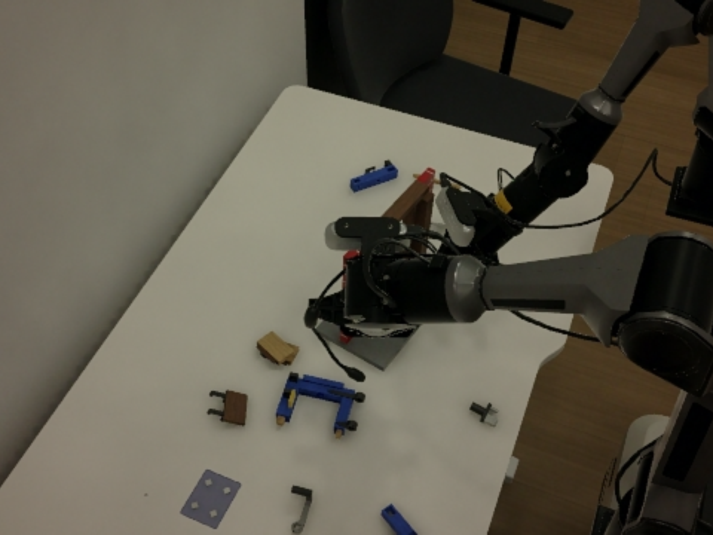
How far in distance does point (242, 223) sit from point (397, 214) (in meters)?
0.333

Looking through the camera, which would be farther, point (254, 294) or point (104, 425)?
point (254, 294)

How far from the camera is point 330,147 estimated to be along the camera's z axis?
155.5 centimetres

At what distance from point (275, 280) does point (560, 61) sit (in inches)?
77.54

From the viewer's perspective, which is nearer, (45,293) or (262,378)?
(45,293)

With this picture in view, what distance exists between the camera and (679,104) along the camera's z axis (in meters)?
2.874

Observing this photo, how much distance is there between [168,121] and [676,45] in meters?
0.705

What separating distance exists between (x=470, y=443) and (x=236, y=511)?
31.1 centimetres

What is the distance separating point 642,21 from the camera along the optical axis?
1035 millimetres

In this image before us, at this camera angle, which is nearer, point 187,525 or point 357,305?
point 357,305

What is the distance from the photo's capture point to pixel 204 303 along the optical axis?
4.308ft

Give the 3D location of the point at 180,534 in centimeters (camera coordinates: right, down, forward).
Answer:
(-21.1, 31.9, 107.5)

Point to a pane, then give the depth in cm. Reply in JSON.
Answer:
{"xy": [217, 488], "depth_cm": 111.2}

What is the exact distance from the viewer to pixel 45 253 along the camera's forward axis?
112.4 centimetres

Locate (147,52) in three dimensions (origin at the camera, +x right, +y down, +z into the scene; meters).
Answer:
(-0.282, -0.290, 1.211)

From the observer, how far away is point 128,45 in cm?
116.0

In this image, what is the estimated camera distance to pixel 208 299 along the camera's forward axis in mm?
1319

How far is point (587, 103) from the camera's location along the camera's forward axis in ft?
3.534
